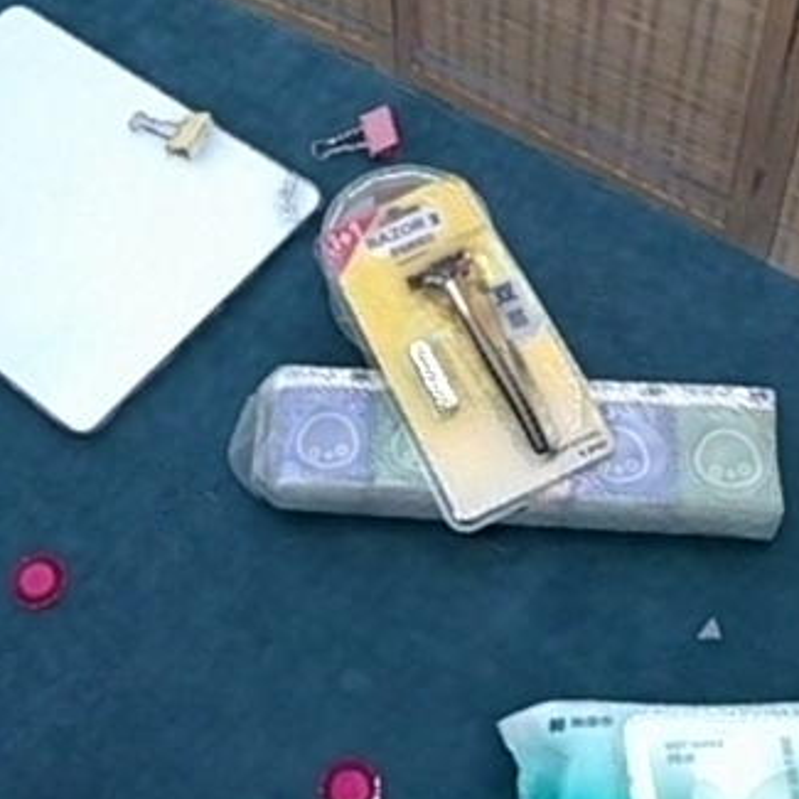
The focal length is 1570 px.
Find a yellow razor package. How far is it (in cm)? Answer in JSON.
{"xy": [468, 345], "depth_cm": 84.5}
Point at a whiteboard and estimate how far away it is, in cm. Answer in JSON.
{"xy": [38, 301], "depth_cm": 97.3}
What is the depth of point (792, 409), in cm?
89.2
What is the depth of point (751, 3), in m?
1.515
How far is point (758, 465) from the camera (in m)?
0.823
